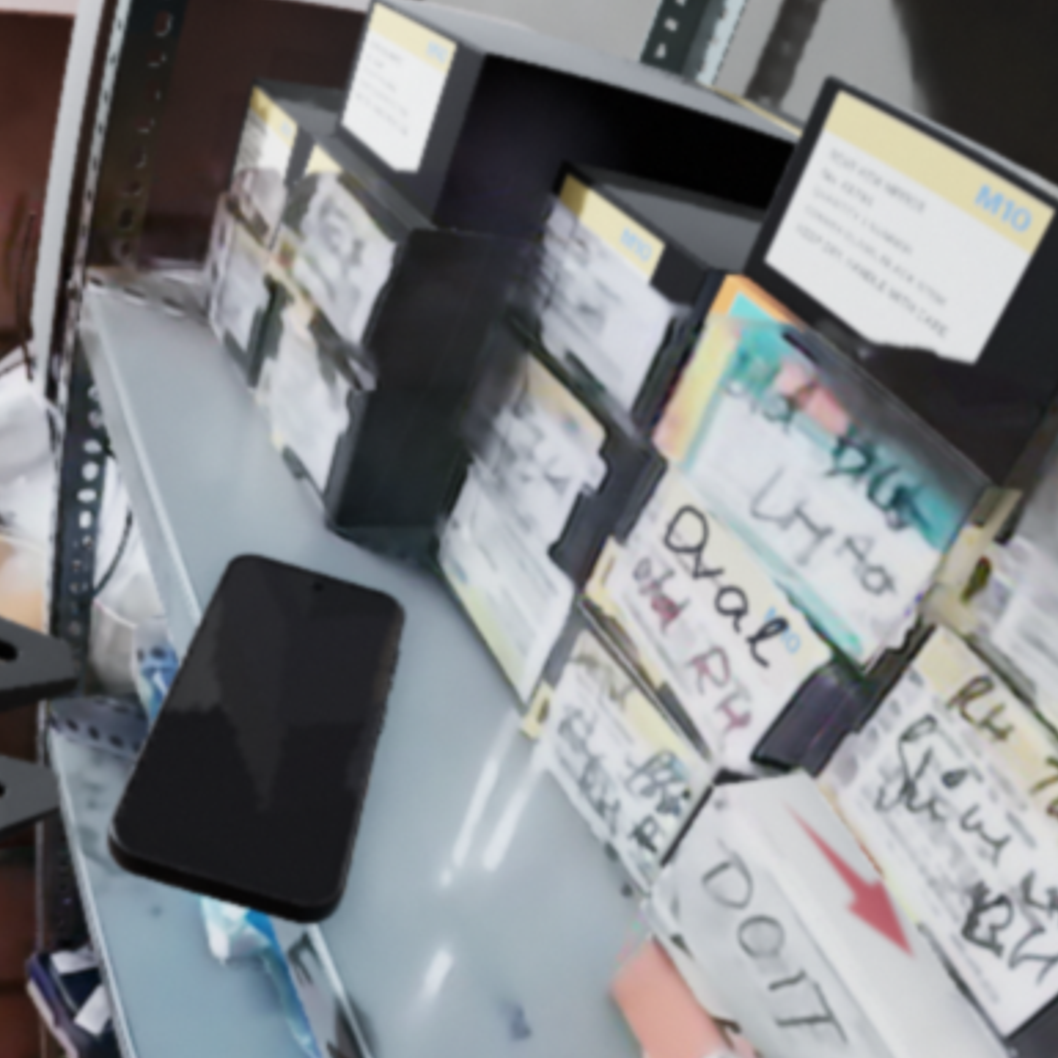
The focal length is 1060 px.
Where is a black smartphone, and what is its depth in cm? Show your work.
Pixel: (256, 737)
Opposite edges: (162, 704), (373, 767)
Size in pixels = √((373 − 162)² + (767 − 704)²) = 220 px
Actual size ≈ 7.2 cm
Distance from the camera = focal length × actual size / size in pixels = 1060 × 7.2 / 220 = 34.7 cm
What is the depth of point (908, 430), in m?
0.24
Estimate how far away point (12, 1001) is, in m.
1.18
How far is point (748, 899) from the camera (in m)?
0.26
